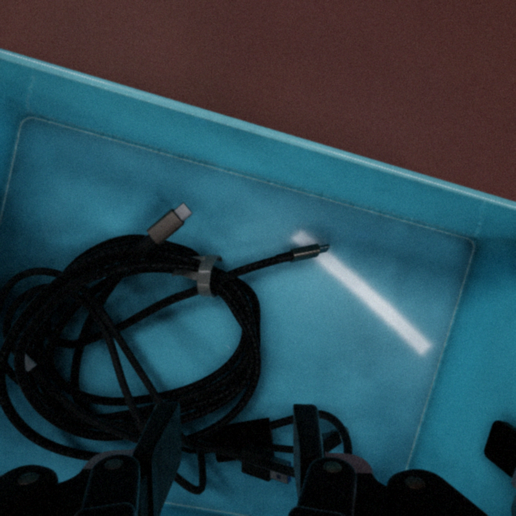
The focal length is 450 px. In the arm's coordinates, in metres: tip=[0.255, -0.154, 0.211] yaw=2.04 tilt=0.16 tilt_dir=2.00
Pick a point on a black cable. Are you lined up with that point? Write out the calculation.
Black cable: at (241, 443)
Spot straight below the gripper: (221, 330)
Offset right in the picture ≈ 0.010 m
Offset up in the picture ≈ -0.070 m
Picture right, in the arm's axes = (cos(yaw), sin(yaw)) = (cos(2.04), sin(2.04)) = (-0.452, 0.892)
Picture up, in the arm's axes = (-sin(yaw), cos(yaw)) = (-0.892, -0.452)
Move = offset right × picture right + offset up × picture up = 0.010 × (-0.452, 0.892) + (-0.070) × (-0.892, -0.452) = (0.058, 0.041) m
New position = tip + move = (0.255, -0.154) + (0.058, 0.041) = (0.313, -0.113) m
Distance to move = √(0.058² + 0.041²) = 0.071 m
Lined up (within 0.02 m)? 0.071 ≥ 0.02, so no
